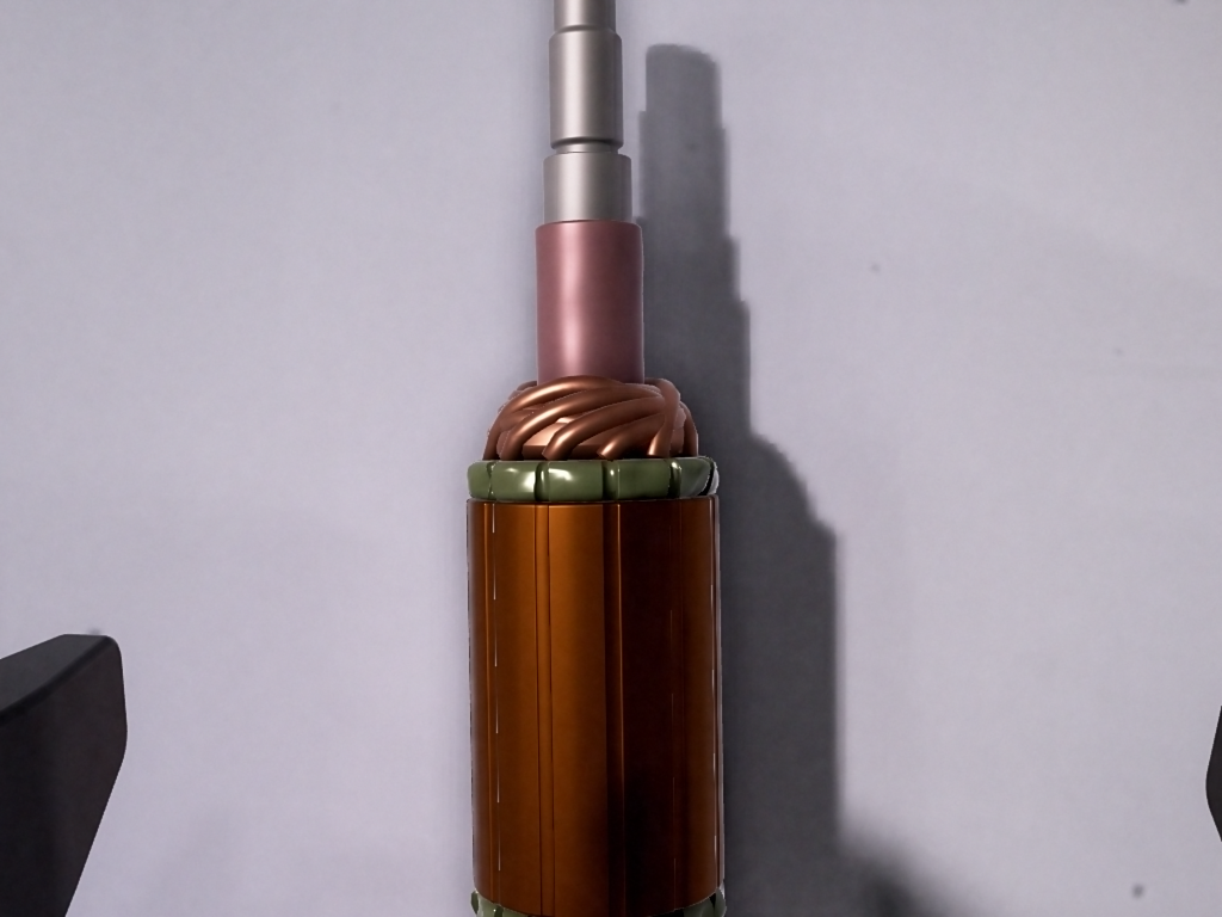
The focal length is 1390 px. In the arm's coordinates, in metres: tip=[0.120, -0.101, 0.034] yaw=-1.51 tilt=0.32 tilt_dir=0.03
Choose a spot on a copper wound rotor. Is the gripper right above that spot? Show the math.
Copper wound rotor: pixel (551, 677)
Spot straight below the gripper: (642, 630)
Offset right in the image ≈ -0.010 m
Offset up in the image ≈ -0.006 m
Image right, in the arm's axes = (cos(yaw), sin(yaw)) = (cos(-1.51), sin(-1.51)) = (0.061, -0.998)
Image up, in the arm's axes = (-sin(yaw), cos(yaw)) = (0.998, 0.061)
Move = offset right × image right + offset up × image up = -0.010 × (0.061, -0.998) + (-0.006) × (0.998, 0.061) = (-0.007, 0.010) m
Target = tip + move = (0.120, -0.101) + (-0.007, 0.010) = (0.113, -0.091) m
Length of the move = √((-0.007)² + 0.010²) = 0.012 m
Lined up (within 0.02 m)? 0.012 < 0.02, so yes
